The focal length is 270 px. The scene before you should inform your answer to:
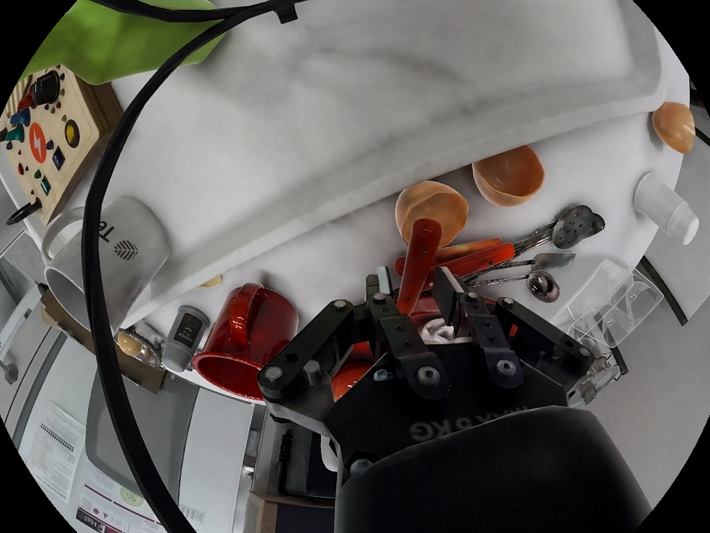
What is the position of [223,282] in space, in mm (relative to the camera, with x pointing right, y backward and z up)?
(-128, -236, -15)

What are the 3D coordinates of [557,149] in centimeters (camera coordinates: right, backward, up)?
(14.5, -13.9, 8.4)

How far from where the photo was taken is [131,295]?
0.15 metres

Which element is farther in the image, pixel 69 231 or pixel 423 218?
pixel 69 231

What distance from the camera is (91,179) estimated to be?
0.15 meters

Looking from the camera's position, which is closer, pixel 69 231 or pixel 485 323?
pixel 485 323

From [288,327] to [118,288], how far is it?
148 millimetres

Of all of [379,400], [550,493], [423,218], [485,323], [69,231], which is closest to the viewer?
[550,493]

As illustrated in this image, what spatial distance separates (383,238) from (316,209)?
0.07 meters

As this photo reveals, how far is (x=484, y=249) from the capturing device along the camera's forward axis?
18.8 cm

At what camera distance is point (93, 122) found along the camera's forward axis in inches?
3.74

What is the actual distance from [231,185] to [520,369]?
0.19 metres

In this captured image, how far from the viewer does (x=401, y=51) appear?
109 mm

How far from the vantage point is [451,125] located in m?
0.13

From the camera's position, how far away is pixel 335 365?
0.11 m

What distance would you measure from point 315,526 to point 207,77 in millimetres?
816

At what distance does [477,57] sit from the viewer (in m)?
0.11
